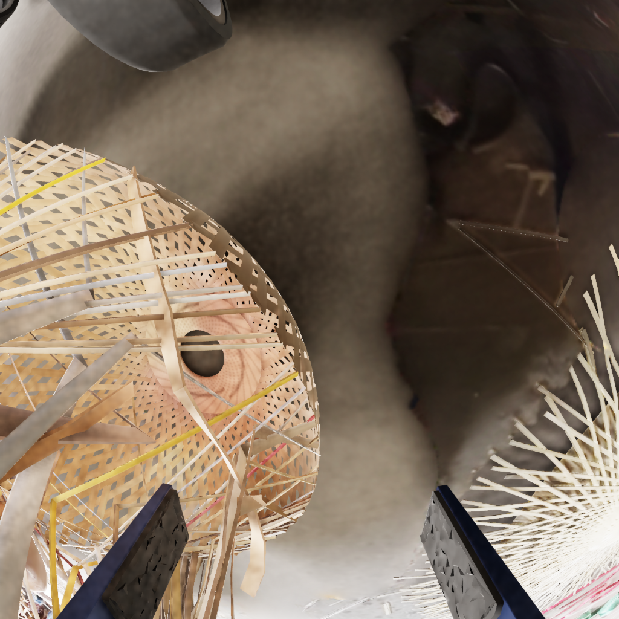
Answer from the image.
estimated 3D distance, the point at [285, 340] to the point at [126, 219]	0.131 m
the point at [42, 143] depth from viewpoint	0.064 m
foreground pick, the point at [109, 352] vs the point at [285, 340]	the point at [109, 352]
the point at [68, 254] distance from viewpoint	0.064 m
viewer distance to the point at [231, 388]	0.229 m
the point at [87, 317] camera distance	0.191 m
